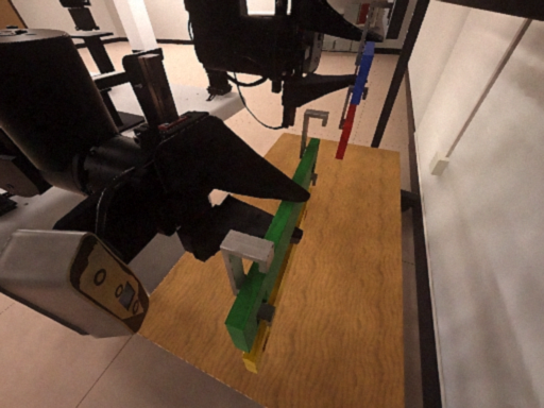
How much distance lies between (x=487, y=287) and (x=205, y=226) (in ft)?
2.572

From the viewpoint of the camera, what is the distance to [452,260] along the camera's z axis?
0.778 m

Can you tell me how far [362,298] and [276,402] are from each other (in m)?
0.175

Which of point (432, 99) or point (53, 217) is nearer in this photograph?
point (53, 217)

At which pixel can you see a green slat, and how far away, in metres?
(244, 326), 0.081 metres

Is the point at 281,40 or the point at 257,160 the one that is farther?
the point at 281,40

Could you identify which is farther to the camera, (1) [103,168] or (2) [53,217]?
(2) [53,217]

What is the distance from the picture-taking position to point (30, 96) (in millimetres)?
124

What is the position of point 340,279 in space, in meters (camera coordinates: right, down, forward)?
(0.110, 0.122, 0.344)

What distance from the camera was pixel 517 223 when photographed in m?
0.535

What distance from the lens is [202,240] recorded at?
6.34 inches

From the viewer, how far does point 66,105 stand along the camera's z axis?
0.446ft

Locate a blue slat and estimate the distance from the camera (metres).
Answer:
[361,77], 0.172 metres

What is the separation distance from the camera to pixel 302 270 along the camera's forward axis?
0.357 meters

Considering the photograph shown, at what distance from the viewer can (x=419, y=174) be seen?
4.543 feet

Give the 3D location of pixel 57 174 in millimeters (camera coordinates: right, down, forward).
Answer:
(-160, -22, 160)

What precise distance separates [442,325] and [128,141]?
3.313ft

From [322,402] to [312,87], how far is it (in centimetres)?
35.6

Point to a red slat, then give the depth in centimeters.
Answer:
(340, 151), 22.0 centimeters

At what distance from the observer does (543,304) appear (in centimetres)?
42.4
